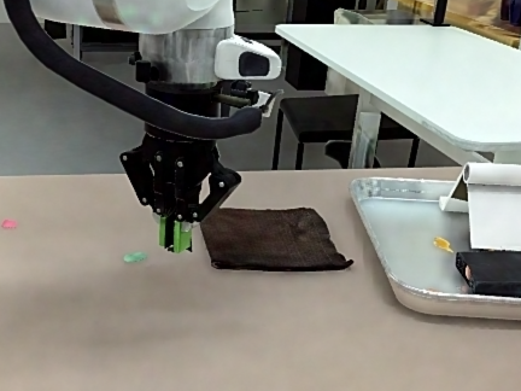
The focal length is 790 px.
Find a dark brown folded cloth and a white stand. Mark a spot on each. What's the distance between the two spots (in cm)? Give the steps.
Dark brown folded cloth: pixel (261, 243), depth ≈ 93.9 cm
White stand: pixel (513, 210), depth ≈ 97.1 cm
Difference across the image ≈ 31.7 cm
Depth difference = 97.1 − 93.9 = 3.2 cm
Distance = √(difference across the image² + depth difference²) = √(31.7² + 3.2²) = 31.9 cm
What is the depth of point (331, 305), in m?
0.826
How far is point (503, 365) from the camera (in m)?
0.735
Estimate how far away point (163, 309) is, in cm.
80.8
